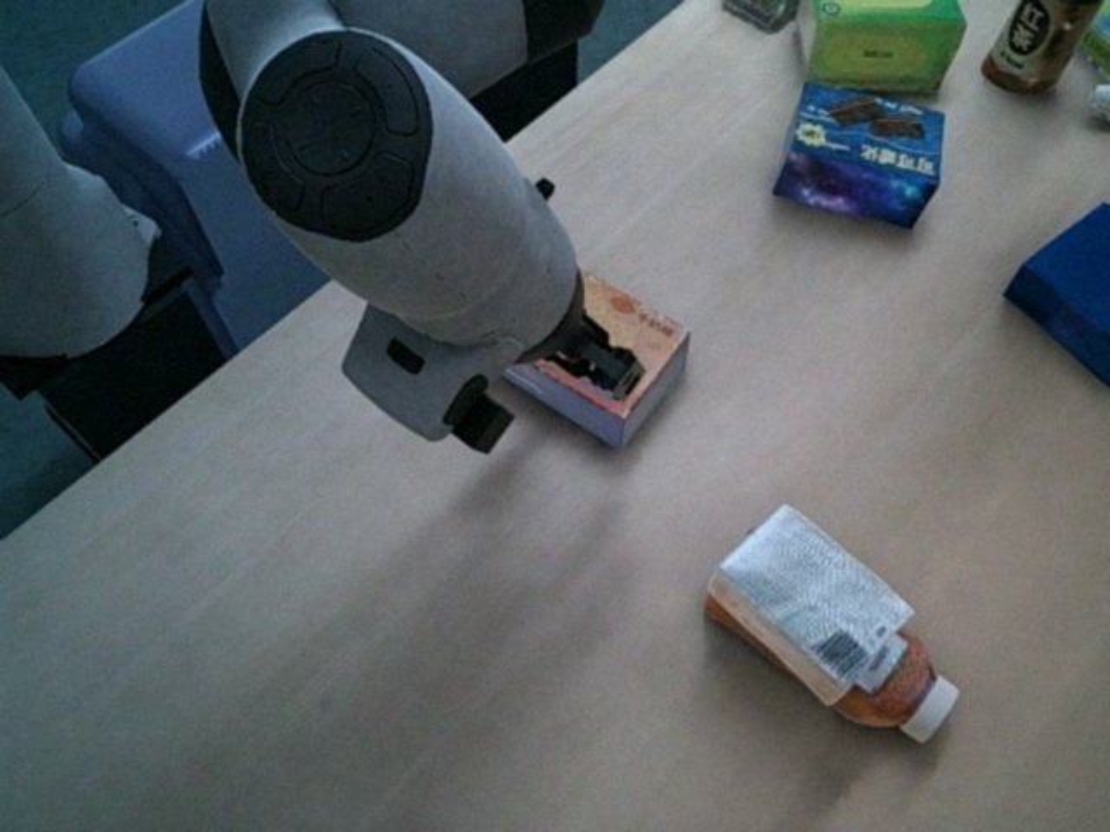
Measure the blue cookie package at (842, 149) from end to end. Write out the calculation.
True span ≈ 13.1 cm
Edge pixels: (785, 136), (939, 173)
Span in the image = √((939 - 785)² + (173 - 136)²) = 158 px
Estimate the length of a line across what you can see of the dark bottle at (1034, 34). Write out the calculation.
True span ≈ 6.8 cm
Edge pixels: (1007, 19), (1073, 56)
Span in the image = √((1073 - 1007)² + (56 - 19)²) = 76 px
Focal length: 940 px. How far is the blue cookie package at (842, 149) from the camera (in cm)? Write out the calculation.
Depth = focal length × true span / span in the image = 940 × 13.1 / 158 = 77.9 cm
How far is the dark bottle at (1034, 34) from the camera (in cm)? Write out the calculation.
Depth = focal length × true span / span in the image = 940 × 6.8 / 76 = 84.1 cm
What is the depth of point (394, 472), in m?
0.71
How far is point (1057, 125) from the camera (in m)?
0.88
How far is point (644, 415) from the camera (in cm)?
71.3
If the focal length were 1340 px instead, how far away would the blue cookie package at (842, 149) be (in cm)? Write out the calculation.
Depth = focal length × true span / span in the image = 1340 × 13.1 / 158 = 111.1 cm
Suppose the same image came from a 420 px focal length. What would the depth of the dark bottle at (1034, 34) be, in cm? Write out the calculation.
Depth = focal length × true span / span in the image = 420 × 6.8 / 76 = 37.6 cm
